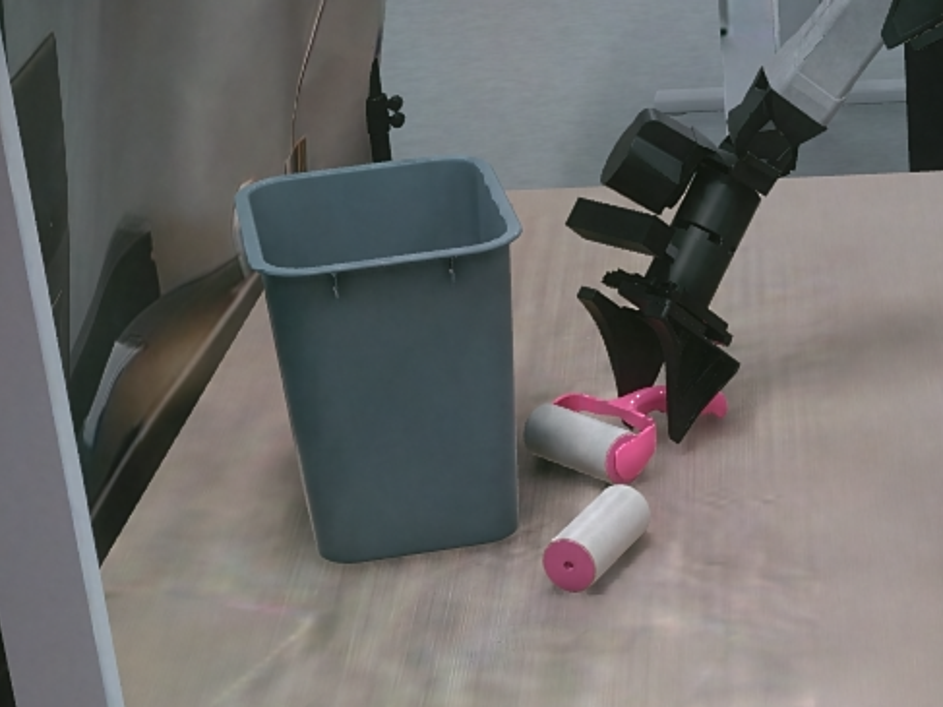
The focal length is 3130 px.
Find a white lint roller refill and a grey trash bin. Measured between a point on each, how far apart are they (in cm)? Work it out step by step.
White lint roller refill: pixel (579, 560), depth: about 224.9 cm
Grey trash bin: pixel (392, 351), depth: about 226.7 cm
Difference across the image: about 20.3 cm
Depth difference = 226.7 - 224.9 = 1.8 cm
Straight-line distance = sqrt(difference across the image^2 + depth difference^2) = sqrt(20.3^2 + 1.8^2) = 20.4 cm
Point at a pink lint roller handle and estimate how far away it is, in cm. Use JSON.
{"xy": [630, 461], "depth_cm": 242.4}
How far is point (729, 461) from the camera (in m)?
2.46
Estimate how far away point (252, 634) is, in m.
2.24
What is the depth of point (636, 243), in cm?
239.6
